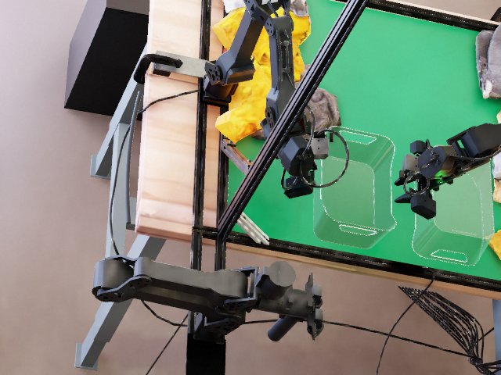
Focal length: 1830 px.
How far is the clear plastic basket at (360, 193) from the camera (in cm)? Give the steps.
Real span ≈ 27.0 cm
Opposite edges: (354, 129), (354, 247)
Span in the image = 247 - 129 = 118 px
Distance from the camera = focal length * real span / span in the image = 1830 * 27.0 / 118 = 418.7 cm
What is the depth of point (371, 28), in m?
4.430
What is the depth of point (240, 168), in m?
3.878
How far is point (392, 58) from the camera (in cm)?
440.1
